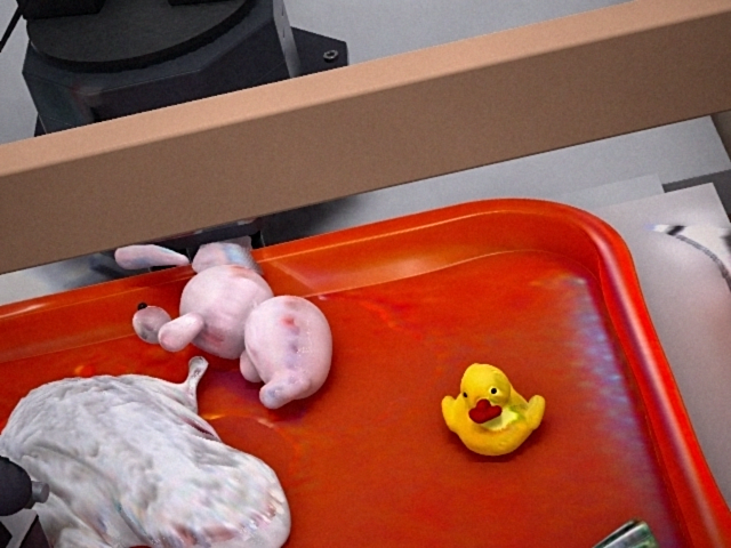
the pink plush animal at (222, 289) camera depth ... 60.9 cm
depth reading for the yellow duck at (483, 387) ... 54.2 cm
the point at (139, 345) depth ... 64.3 cm
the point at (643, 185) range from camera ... 67.4 cm
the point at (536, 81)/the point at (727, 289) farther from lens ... the point at (727, 289)
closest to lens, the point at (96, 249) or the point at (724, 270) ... the point at (96, 249)
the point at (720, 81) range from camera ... 26.0 cm
